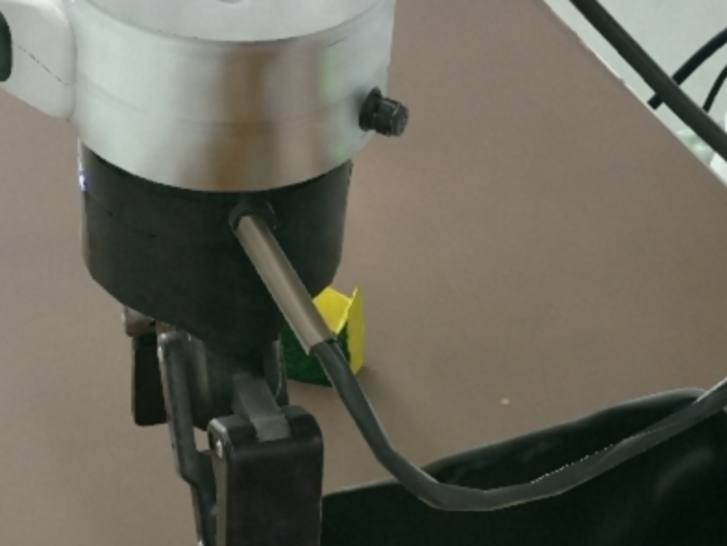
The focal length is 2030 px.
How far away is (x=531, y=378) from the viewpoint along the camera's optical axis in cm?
97.9

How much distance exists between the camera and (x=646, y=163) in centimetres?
112.1

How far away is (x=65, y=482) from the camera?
2.930ft

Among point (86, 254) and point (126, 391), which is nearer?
point (86, 254)

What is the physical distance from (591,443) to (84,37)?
35.4cm

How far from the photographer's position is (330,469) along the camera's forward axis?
3.012 ft

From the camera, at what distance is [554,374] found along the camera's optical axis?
0.983m

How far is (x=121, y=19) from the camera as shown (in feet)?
1.578

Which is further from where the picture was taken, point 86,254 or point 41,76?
point 86,254

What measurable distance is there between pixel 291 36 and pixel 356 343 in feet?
1.559

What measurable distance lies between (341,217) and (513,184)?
1.797 ft

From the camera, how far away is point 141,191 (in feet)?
1.711

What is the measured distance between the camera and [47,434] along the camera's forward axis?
2.998ft

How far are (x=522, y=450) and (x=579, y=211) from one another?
0.322 metres

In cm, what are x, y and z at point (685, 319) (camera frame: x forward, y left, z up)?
(102.6, -16.2, -2.3)

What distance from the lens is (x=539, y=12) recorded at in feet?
4.018

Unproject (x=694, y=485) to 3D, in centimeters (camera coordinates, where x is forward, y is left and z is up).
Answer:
(79.1, -12.8, -8.3)

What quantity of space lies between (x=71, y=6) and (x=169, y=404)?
0.133m

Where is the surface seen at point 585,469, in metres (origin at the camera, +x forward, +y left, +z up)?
(0.556, -0.061, -0.054)

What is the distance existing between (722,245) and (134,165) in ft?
2.026

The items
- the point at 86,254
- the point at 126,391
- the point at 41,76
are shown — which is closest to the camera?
the point at 41,76

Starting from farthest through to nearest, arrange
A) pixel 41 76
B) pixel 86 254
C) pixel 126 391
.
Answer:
1. pixel 126 391
2. pixel 86 254
3. pixel 41 76

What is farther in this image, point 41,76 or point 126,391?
point 126,391
